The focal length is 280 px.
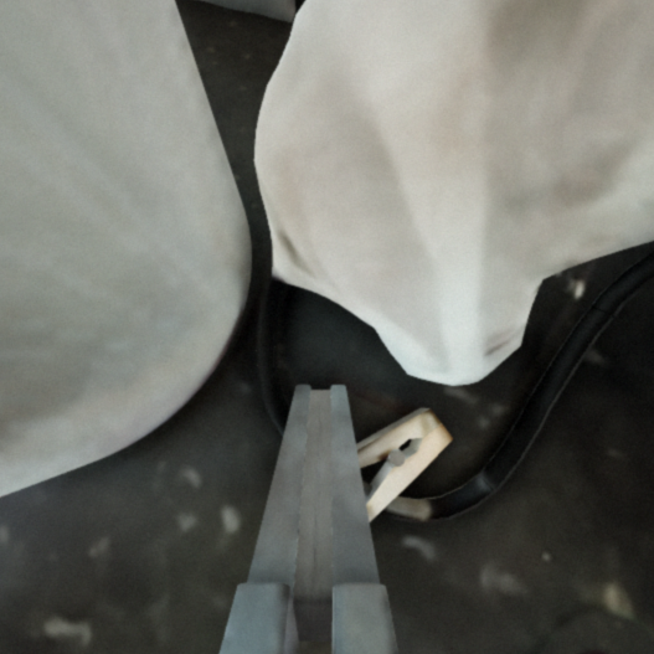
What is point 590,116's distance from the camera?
34mm

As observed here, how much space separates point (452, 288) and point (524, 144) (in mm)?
21

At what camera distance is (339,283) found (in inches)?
2.40

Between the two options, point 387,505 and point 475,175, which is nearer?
point 475,175

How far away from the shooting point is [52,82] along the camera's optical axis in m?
0.03

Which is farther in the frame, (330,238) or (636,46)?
(330,238)

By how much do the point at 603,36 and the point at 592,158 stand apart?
1.1cm

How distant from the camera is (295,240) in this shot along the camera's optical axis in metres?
0.07

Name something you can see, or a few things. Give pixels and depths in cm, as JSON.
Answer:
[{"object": "clothes peg", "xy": [380, 447], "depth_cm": 9.0}]

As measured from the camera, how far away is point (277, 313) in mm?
103

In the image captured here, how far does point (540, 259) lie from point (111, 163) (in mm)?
68

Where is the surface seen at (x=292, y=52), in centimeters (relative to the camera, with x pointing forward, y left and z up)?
(4.8, 0.5, 4.3)

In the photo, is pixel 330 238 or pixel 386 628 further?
pixel 330 238

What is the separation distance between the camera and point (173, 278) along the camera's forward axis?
59 millimetres

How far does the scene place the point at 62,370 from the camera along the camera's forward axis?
4.4 cm

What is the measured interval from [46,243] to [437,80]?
0.165 feet

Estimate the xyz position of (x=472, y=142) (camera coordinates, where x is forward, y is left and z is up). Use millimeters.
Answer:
(39, -19, 24)

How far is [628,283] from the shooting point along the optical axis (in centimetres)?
8.9
